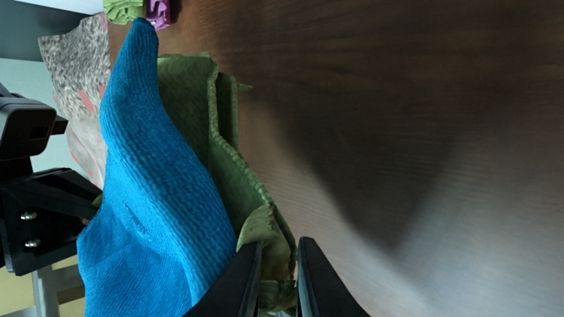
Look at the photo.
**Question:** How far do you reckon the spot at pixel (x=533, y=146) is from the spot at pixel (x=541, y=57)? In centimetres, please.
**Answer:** 4.6 centimetres

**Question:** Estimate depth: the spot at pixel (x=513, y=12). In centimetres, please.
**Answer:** 16.6 centimetres

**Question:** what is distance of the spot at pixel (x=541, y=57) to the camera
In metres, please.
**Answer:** 0.159 metres

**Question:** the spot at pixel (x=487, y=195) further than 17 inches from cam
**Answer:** no

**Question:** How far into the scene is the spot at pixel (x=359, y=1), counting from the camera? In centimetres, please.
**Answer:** 23.7 centimetres

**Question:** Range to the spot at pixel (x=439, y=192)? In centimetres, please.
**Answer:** 20.3 centimetres

